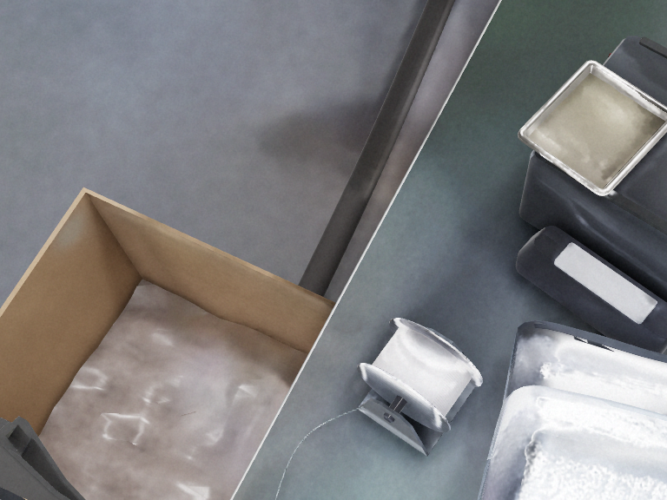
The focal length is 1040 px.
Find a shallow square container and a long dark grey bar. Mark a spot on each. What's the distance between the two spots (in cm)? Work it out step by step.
Shallow square container: pixel (597, 142), depth ≈ 66.5 cm
Long dark grey bar: pixel (392, 111), depth ≈ 161.8 cm
Gap in the image plane ≈ 14.7 cm
Depth gap = 161.8 - 66.5 = 95.3 cm
Distance = sqrt(gap in the image plane^2 + depth gap^2) = sqrt(14.7^2 + 95.3^2) = 96.4 cm
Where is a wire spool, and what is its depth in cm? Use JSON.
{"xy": [415, 369], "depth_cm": 66.1}
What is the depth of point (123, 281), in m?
1.29
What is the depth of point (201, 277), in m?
1.18
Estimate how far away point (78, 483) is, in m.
1.23
